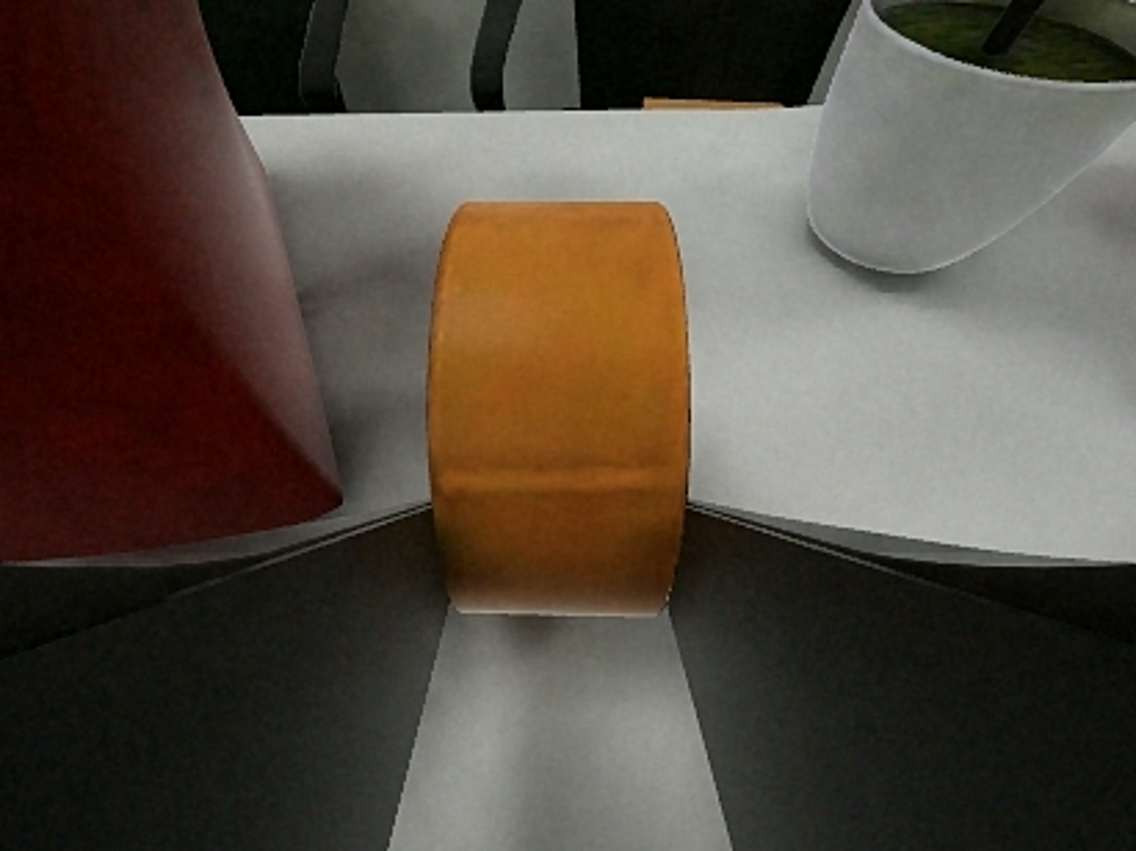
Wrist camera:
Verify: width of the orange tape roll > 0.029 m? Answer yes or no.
Yes.
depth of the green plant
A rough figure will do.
Somewhere near 0.15 m.
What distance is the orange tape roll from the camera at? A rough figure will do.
Approximately 0.08 m.
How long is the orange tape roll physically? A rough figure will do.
Approximately 0.08 m.
